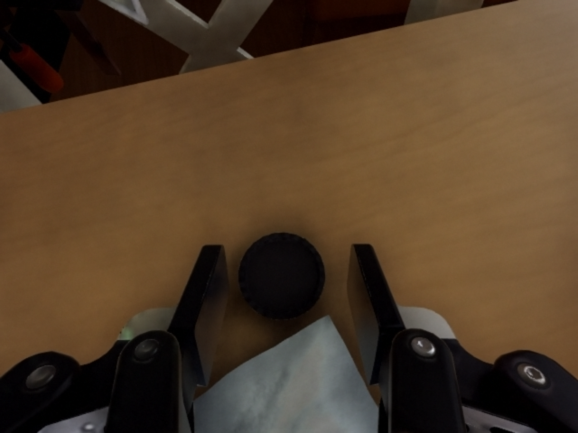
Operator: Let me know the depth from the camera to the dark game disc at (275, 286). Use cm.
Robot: 12.2 centimetres
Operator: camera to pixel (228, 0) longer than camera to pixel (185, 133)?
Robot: yes
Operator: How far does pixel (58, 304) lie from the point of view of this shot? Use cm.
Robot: 12.6 centimetres
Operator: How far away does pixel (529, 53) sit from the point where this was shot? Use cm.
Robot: 15.8 centimetres
